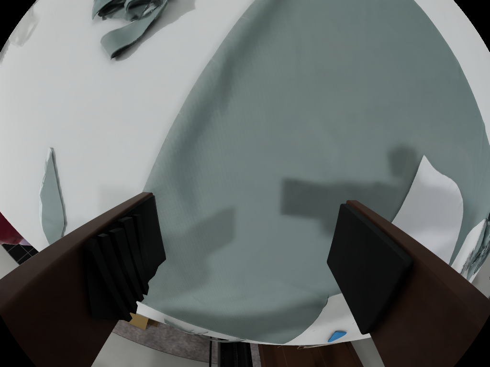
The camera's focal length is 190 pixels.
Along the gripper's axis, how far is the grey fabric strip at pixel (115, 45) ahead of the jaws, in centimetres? 4.9 cm
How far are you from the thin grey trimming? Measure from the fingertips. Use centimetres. 19.8 cm
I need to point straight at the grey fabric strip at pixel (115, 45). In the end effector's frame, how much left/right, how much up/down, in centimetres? 9.4 cm to the left / 10.5 cm up
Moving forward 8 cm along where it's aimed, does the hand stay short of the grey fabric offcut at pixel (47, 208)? Nope
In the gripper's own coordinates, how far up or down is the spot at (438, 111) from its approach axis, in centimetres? 8.0 cm up
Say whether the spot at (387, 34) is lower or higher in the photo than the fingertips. Higher
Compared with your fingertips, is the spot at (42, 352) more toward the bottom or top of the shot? Bottom
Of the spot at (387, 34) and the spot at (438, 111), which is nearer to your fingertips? The spot at (387, 34)
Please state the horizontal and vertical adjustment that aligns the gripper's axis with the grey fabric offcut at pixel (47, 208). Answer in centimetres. 20.4 cm to the left / 2.1 cm down
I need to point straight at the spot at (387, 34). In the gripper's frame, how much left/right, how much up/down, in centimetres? 12.7 cm to the right / 14.0 cm up
